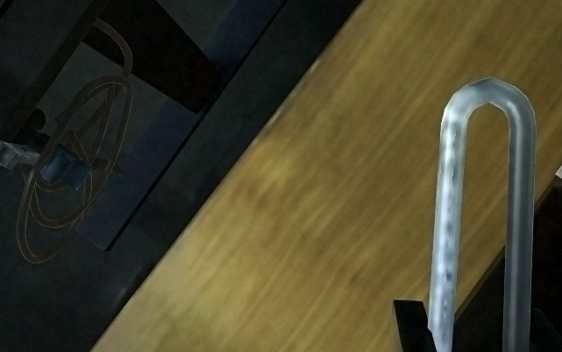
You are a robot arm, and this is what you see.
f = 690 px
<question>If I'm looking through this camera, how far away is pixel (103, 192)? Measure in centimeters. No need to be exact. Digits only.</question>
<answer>116</answer>
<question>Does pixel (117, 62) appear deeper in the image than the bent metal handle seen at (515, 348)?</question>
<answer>Yes</answer>
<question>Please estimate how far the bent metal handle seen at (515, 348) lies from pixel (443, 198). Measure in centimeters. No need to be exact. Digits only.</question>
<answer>3</answer>
